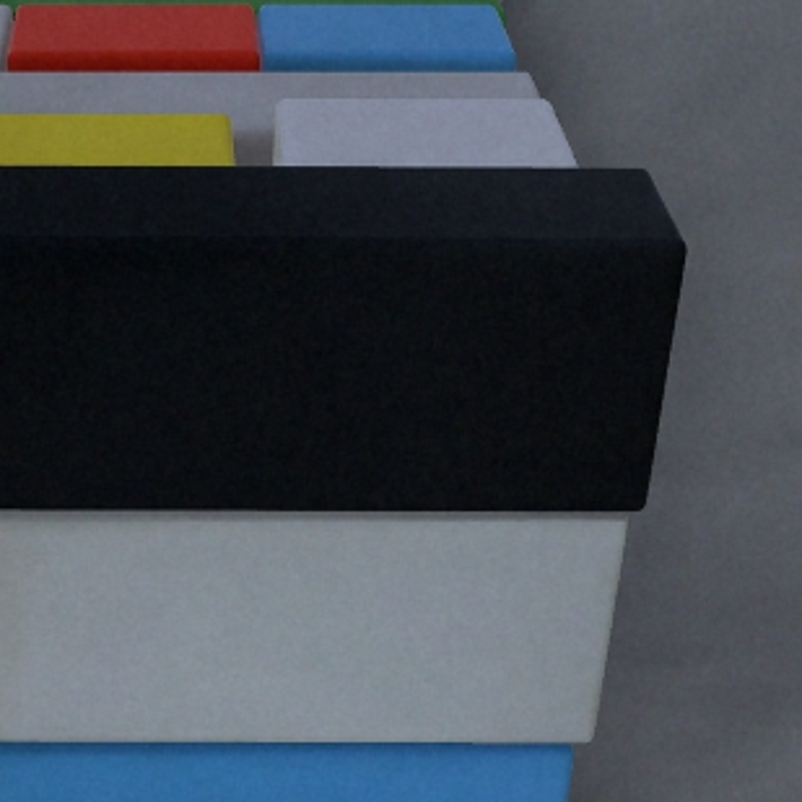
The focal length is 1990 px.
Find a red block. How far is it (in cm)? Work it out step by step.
Pixel: (42, 27)
Opposite edges: (10, 38), (256, 38)
Span in the image = 256 - 10 = 246 px
Real span ≈ 1.6 cm
Depth = focal length · real span / span in the image = 1990 · 1.6 / 246 = 12.9 cm
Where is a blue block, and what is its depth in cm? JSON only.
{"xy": [455, 42], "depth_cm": 12.9}
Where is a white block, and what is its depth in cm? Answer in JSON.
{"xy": [429, 613], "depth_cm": 11.3}
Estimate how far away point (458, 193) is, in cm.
10.5
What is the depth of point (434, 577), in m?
0.11
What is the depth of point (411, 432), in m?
0.11
